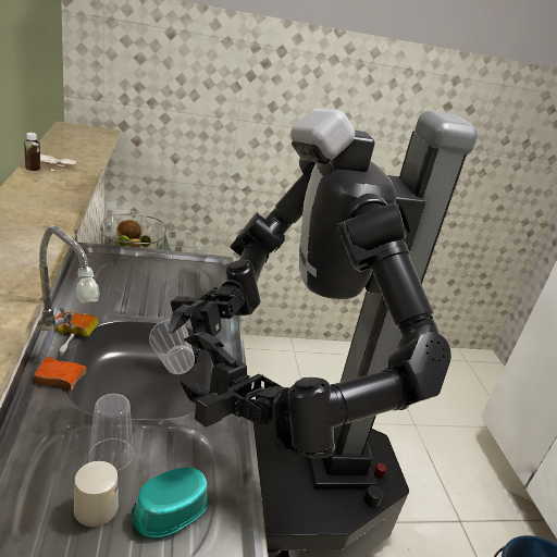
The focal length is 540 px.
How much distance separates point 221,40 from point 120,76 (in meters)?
0.44

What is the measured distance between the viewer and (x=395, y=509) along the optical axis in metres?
1.83

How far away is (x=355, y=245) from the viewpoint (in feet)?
3.76

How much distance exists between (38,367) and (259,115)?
151.0cm

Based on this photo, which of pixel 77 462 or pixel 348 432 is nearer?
pixel 77 462

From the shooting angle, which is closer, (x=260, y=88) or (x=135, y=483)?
(x=135, y=483)

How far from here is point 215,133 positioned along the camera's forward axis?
7.785ft

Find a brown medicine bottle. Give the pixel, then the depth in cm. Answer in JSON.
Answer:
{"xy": [32, 164], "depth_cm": 174.2}

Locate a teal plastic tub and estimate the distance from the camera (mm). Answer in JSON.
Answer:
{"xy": [172, 505], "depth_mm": 948}

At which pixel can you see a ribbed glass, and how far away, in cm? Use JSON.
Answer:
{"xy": [177, 359], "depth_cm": 113.1}

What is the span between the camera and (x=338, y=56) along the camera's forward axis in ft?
7.46

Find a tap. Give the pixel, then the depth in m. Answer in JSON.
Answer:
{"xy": [85, 295], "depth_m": 0.954}

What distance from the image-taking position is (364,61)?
2299mm

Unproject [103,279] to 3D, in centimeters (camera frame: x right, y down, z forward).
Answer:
(-54.2, 0.2, 166.1)

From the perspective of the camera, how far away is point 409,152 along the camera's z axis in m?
1.40

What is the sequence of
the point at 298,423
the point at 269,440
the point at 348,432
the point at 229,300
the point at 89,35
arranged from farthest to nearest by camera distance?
the point at 89,35 → the point at 269,440 → the point at 348,432 → the point at 229,300 → the point at 298,423

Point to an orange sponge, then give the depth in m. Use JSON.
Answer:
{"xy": [42, 376], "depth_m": 1.216}

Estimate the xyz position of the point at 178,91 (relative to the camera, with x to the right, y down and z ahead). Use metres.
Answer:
(-0.421, -0.789, 2.264)

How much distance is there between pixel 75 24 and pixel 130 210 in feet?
2.62

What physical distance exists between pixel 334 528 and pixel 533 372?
3.388 feet

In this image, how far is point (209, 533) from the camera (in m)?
0.98

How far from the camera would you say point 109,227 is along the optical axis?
2.54 metres
